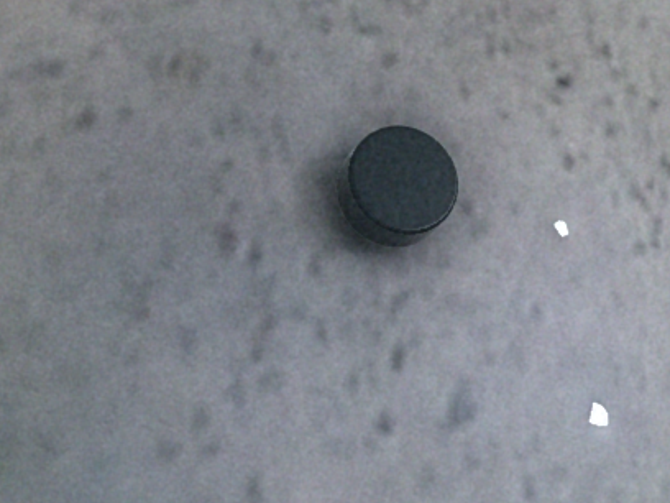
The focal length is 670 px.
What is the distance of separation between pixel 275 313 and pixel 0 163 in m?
0.037

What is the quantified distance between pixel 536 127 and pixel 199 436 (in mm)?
62

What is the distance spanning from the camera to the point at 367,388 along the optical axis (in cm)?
8.3

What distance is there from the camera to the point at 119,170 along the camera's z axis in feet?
0.270

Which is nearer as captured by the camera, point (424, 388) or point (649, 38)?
point (424, 388)

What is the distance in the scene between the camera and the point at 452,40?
0.319ft

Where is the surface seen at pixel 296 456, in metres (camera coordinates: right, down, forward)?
(-0.004, 0.023, 0.079)

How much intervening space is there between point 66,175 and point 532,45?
0.070m

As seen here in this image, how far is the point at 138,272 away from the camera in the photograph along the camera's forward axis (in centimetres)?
8.0

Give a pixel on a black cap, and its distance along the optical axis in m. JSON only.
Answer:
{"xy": [399, 165], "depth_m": 0.080}

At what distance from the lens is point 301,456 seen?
3.12 inches

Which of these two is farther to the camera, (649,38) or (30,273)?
(649,38)

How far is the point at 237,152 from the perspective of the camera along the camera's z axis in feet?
0.282

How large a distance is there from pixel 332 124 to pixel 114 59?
30 mm

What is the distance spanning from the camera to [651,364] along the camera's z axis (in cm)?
9.1

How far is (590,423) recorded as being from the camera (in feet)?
0.287

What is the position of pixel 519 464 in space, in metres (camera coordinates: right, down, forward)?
(0.023, 0.026, 0.084)
